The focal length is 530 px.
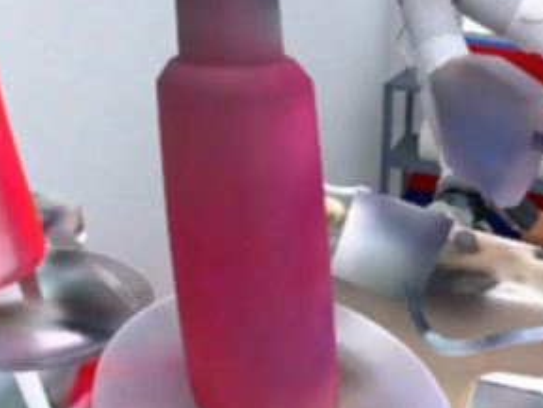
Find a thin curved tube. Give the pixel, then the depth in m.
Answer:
[442,344], 0.345 m

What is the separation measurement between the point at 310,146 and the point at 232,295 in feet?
0.117

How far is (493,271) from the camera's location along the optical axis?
0.373 meters

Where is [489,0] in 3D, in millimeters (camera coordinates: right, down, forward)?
(316, -301, 692)

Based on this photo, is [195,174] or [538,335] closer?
[195,174]

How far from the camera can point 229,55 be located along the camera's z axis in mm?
100

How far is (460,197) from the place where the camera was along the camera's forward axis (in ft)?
2.096

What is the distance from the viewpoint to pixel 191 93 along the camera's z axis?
0.328 ft

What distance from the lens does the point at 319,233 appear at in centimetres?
11.3

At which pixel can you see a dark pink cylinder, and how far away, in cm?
[215,231], 10.8 cm

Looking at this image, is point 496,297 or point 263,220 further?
point 496,297

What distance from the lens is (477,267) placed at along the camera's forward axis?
37.8cm

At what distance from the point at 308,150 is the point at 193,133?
23mm

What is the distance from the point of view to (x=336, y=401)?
0.135 meters

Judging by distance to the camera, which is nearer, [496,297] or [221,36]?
[221,36]

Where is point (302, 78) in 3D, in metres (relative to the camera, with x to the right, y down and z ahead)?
(0.006, -0.025, 0.104)

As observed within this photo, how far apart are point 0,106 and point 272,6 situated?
0.132m

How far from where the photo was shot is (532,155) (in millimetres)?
298

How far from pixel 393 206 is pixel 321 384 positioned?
23.8 centimetres
